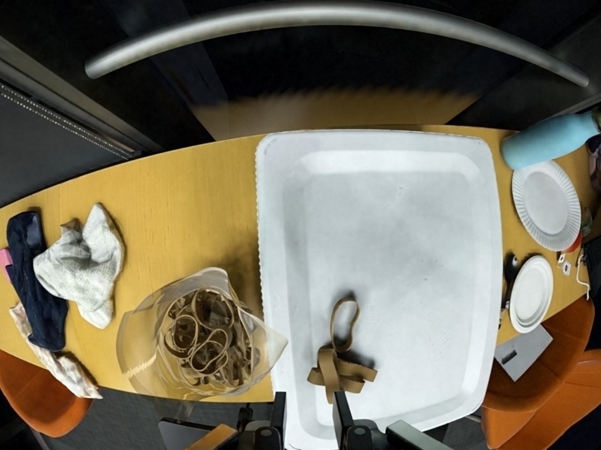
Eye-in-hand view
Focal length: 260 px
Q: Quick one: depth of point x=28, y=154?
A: Approximately 11.1 inches
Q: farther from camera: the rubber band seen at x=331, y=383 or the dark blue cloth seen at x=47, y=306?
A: The dark blue cloth
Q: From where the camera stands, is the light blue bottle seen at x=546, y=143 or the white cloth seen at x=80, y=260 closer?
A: The light blue bottle
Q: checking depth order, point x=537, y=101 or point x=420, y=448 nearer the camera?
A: Point x=420, y=448
